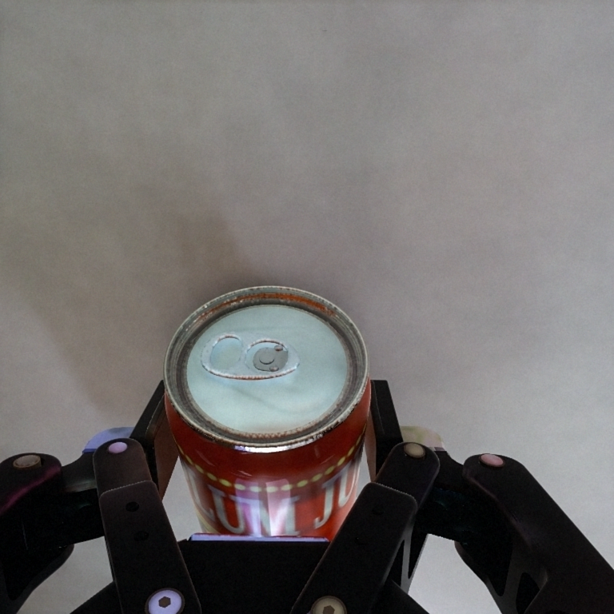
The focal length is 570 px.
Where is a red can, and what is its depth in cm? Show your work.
Location: (295, 464)
Edges: (165, 405), (367, 416)
Apparent span = √((367 − 165)² + (416 − 405)²) = 202 px
Real span ≈ 5.2 cm
Depth = focal length × real span / apparent span = 570 × 5.2 / 202 = 14.7 cm
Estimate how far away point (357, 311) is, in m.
0.213
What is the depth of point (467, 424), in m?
0.252
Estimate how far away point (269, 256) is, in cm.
19.8
